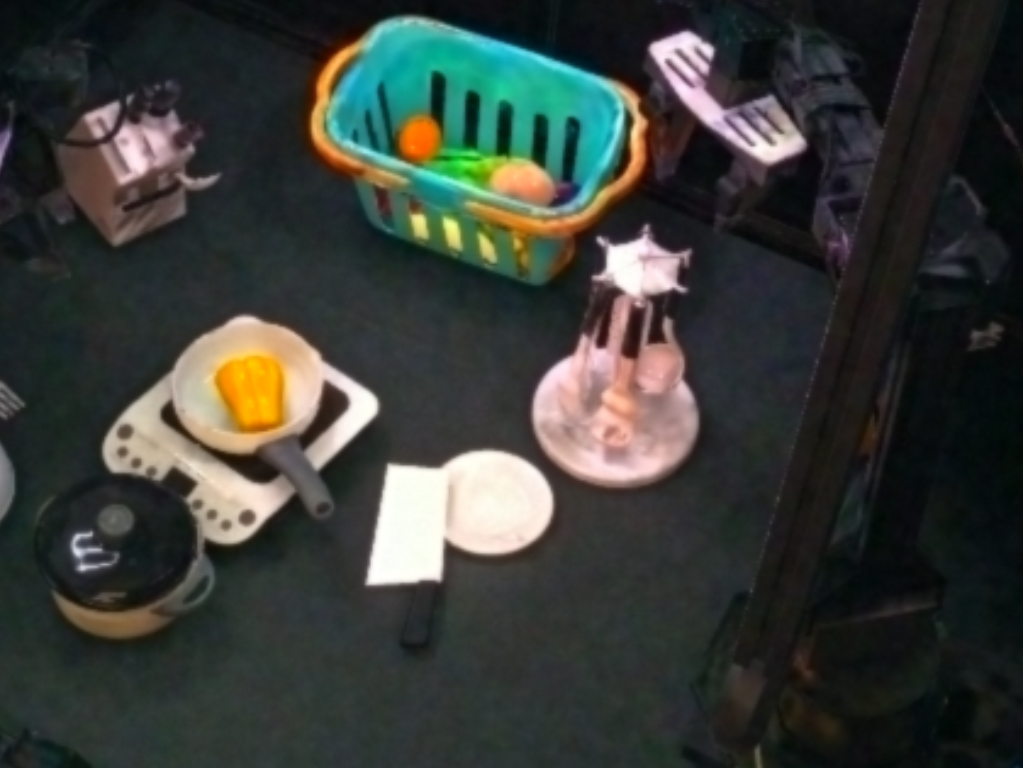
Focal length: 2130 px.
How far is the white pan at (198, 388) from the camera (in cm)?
177.5
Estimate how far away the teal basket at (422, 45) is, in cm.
183.9
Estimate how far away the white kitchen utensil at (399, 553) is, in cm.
170.4
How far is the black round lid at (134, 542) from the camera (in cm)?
152.9
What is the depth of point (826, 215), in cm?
132.4
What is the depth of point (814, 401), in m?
0.690
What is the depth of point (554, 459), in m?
1.735
